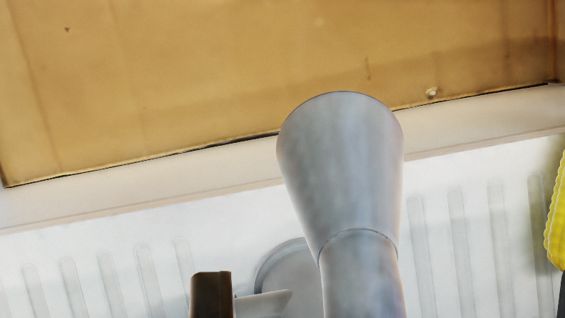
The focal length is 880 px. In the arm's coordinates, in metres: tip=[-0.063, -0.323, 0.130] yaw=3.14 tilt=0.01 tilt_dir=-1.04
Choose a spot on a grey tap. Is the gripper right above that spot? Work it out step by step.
Grey tap: pixel (364, 148)
Going straight down, the gripper lands at: (352, 216)
Gap right in the picture ≈ 0.006 m
Gap up in the picture ≈ 0.012 m
Picture right, in the arm's axes = (cos(yaw), sin(yaw)) = (cos(3.14), sin(3.14)) = (-1.000, 0.002)
Picture up, in the arm's axes = (-sin(yaw), cos(yaw)) = (-0.002, -1.000)
Move = gap right * picture right + gap up * picture up = 0.006 * (-1.000, 0.002) + 0.012 * (-0.002, -1.000) = (-0.006, -0.012) m
New position = tip + move = (-0.063, -0.323) + (-0.006, -0.012) = (-0.069, -0.335) m
Length of the move = sqrt((-0.006)^2 + (-0.012)^2) = 0.013 m
Lined up (within 0.02 m)? 0.013 < 0.02, so yes
